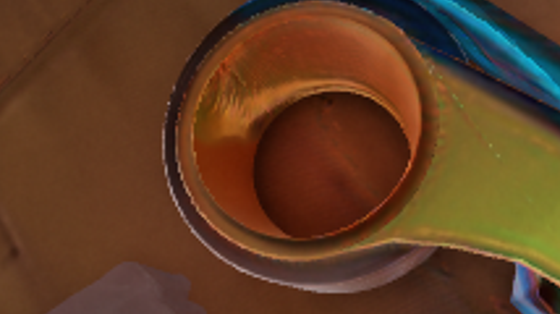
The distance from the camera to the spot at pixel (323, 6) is 16.9 centimeters.
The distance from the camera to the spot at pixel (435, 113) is 15.1 centimeters.
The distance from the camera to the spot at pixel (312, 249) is 15.0 centimeters.
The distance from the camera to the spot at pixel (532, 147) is 14.2 centimeters.
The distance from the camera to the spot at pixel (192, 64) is 18.1 centimeters.
